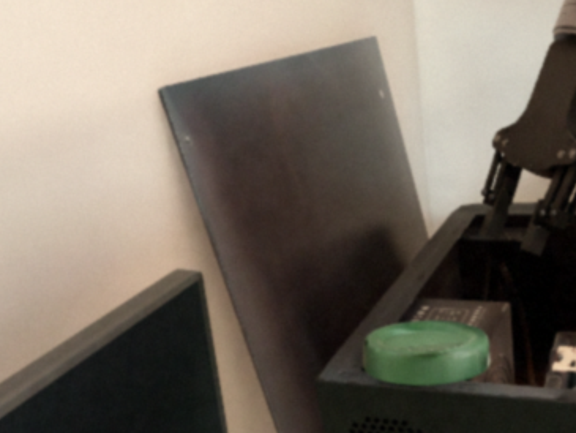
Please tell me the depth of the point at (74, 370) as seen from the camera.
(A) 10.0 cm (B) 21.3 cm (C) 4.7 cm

B

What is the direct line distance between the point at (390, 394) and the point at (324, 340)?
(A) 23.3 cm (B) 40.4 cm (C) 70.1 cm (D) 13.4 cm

D

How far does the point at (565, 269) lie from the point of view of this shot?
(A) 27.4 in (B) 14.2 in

A

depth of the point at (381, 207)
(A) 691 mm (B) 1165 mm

A

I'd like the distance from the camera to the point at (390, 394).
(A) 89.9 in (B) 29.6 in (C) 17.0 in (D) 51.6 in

C

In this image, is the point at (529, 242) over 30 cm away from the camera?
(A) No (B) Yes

B

